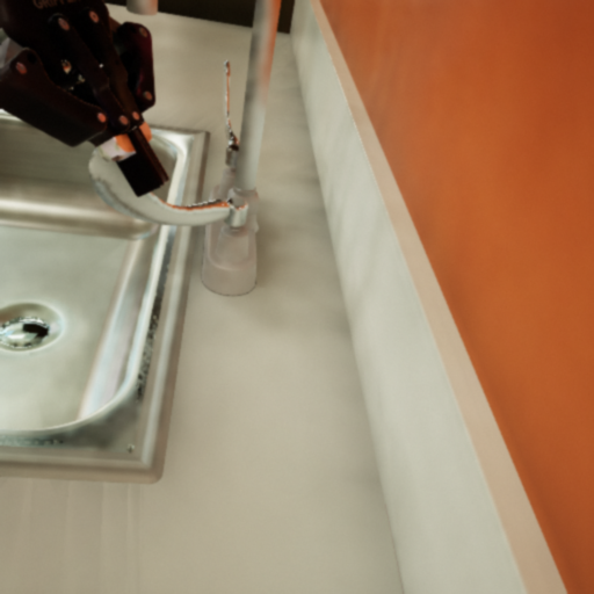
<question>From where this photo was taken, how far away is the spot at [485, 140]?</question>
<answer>291 mm</answer>
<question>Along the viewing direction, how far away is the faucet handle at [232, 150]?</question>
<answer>515 mm</answer>
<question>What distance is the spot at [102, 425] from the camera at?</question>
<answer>344 mm</answer>
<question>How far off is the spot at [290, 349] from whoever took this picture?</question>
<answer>425 mm</answer>
